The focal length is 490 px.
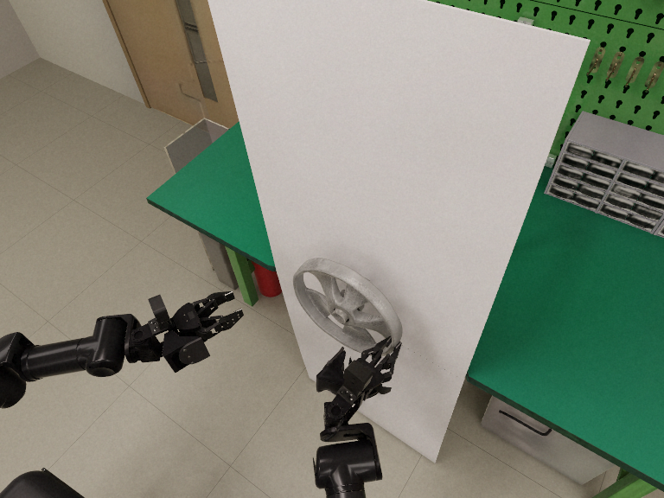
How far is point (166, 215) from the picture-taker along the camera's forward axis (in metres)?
2.80

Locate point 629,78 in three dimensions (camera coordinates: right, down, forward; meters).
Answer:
(0.805, -0.462, 1.325)

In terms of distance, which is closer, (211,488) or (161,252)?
(211,488)

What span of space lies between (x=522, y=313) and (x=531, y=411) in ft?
0.89

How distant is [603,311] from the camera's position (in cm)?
131.4

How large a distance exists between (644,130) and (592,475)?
1170mm

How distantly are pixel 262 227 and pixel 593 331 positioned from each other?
0.99 m

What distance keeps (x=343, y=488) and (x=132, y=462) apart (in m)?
1.39

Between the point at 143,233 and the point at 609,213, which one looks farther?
the point at 143,233

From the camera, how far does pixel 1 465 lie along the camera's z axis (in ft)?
6.46

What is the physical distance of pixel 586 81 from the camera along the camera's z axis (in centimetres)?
143.4

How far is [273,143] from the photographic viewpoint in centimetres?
103.1

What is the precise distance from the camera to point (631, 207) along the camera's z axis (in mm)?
1450

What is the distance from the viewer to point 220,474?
6.253ft

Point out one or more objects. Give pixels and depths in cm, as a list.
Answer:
- gray spoked wheel [308, 300]: 125.2 cm

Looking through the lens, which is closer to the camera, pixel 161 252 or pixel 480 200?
pixel 480 200

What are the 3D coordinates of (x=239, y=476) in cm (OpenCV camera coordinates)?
(-35.6, 88.2, 189.6)

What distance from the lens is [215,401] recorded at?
6.862 feet
